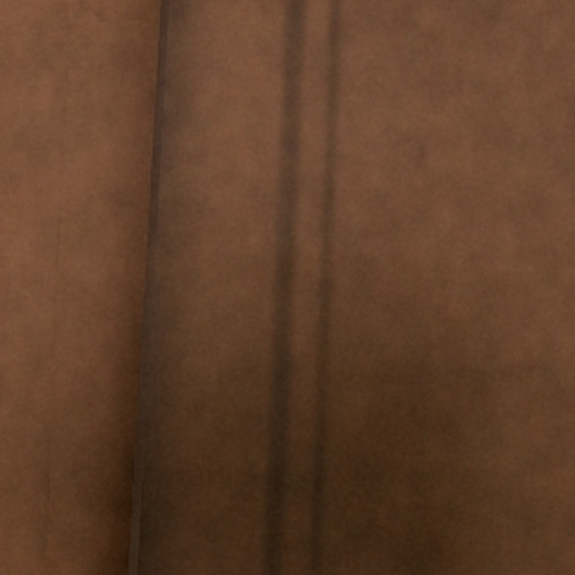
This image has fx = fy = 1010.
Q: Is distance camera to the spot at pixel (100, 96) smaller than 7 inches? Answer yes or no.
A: Yes
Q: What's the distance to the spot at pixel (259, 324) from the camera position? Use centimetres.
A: Roughly 10.4 centimetres
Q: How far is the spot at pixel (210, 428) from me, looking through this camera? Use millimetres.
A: Roughly 102 millimetres
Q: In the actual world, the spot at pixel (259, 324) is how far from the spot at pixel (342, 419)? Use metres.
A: Roughly 0.013 metres
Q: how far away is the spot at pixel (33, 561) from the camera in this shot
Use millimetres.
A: Roughly 104 millimetres
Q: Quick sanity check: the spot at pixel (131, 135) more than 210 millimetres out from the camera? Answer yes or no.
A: No
